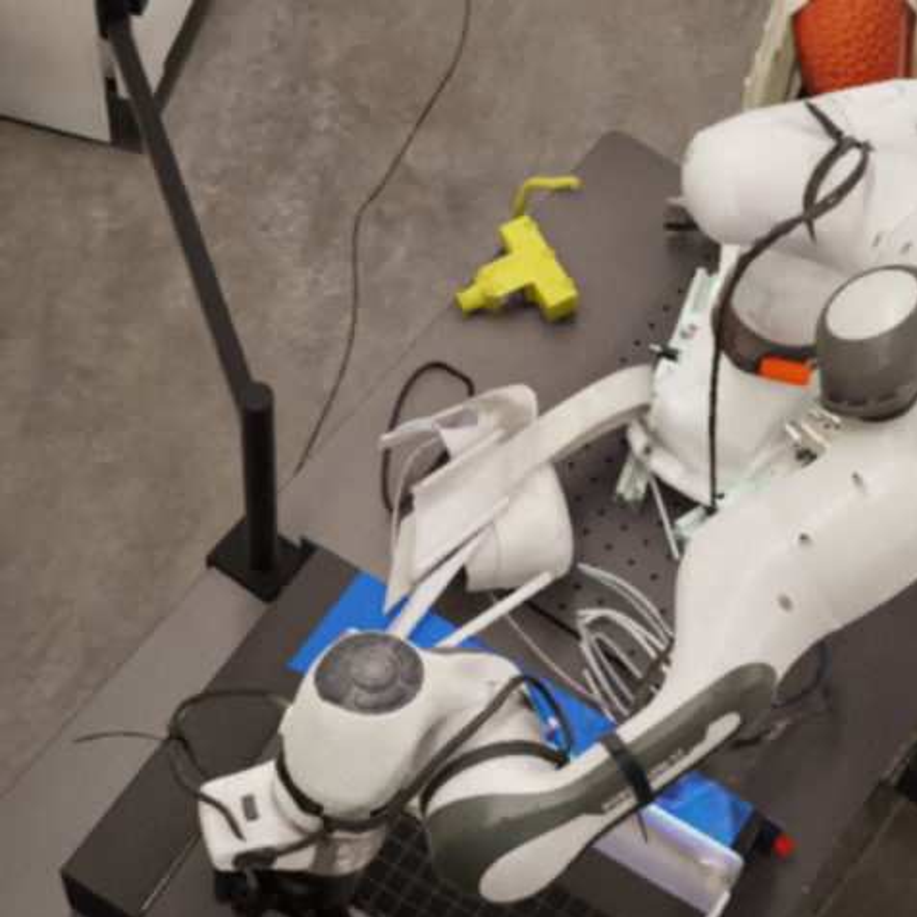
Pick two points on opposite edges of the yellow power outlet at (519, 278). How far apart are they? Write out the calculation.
Real size ~ 10.4 cm
Opposite edges: (464, 313), (554, 257)
Apparent size = sqrt((554 - 464)**2 + (313 - 257)**2) = 106 px
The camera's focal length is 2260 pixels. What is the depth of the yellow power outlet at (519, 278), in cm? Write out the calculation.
Distance = focal length * real size / apparent size = 2260 * 10.4 / 106 = 221.7 cm
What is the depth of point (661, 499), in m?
2.11
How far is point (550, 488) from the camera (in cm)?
198.8
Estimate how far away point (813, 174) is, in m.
1.75
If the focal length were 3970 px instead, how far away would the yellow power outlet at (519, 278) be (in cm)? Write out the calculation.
Distance = focal length * real size / apparent size = 3970 * 10.4 / 106 = 389.5 cm
